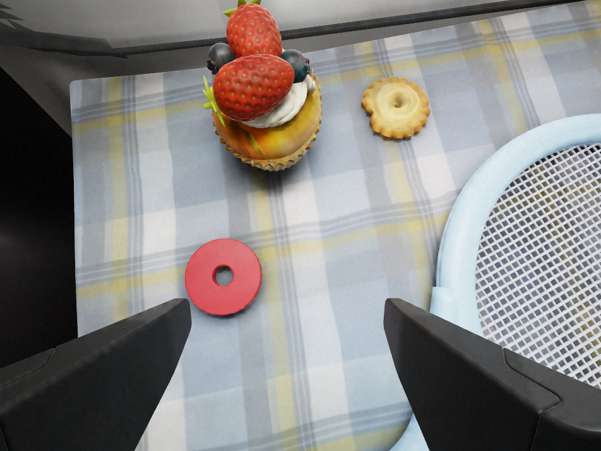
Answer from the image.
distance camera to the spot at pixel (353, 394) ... 15.5 cm
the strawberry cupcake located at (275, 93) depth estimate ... 12.3 cm
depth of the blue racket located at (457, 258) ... 15.3 cm
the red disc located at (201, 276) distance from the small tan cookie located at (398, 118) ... 15.7 cm
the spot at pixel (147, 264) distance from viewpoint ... 17.0 cm
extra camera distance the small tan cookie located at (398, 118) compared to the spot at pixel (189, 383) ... 2.6 cm
